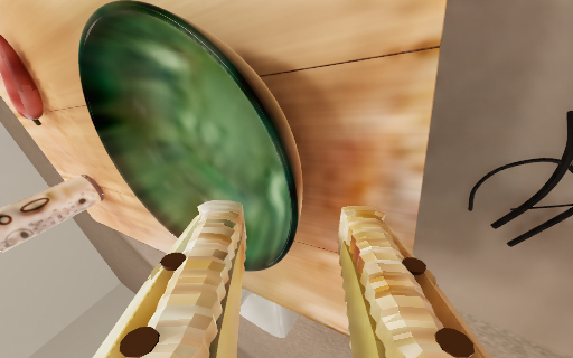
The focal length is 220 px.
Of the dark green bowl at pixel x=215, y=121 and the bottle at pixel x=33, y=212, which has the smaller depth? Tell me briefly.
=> Should be the dark green bowl.
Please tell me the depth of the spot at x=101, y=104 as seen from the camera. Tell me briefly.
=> 0.177 metres or so.
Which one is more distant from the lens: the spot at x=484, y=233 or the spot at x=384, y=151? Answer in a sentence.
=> The more distant is the spot at x=484, y=233.
